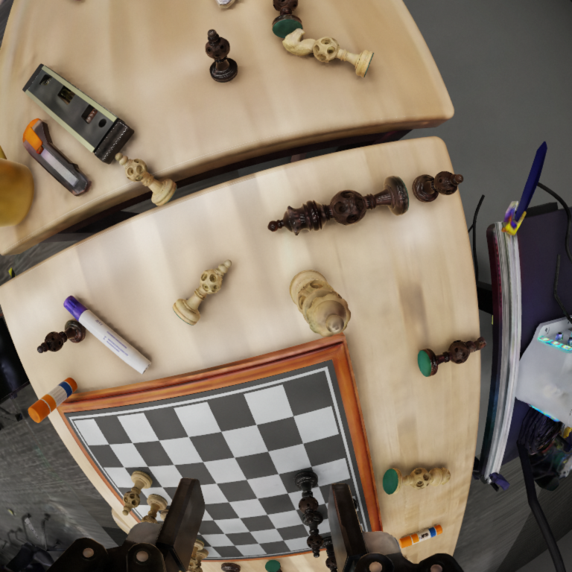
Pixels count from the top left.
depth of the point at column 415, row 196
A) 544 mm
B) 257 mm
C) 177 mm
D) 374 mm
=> B
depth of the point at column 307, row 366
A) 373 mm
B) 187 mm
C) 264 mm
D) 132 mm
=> C
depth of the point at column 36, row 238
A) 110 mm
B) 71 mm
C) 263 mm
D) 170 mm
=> C
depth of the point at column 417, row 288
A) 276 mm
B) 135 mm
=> A
